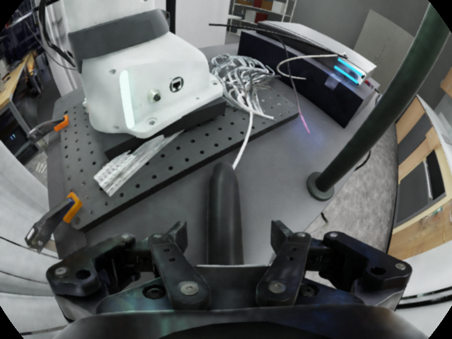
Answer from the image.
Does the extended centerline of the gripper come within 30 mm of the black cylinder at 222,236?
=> yes
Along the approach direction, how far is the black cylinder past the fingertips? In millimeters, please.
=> about 29 mm
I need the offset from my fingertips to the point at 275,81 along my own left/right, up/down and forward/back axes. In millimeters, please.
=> right by 133 mm, then up by 290 mm, then forward by 298 mm
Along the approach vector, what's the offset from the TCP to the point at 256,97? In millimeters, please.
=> about 184 mm
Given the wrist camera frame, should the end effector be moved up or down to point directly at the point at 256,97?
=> up
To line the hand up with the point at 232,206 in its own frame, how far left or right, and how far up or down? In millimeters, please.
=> right by 4 mm, then up by 11 mm
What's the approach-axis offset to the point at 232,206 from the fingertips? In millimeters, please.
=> about 50 mm
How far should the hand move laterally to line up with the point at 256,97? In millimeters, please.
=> right by 56 mm
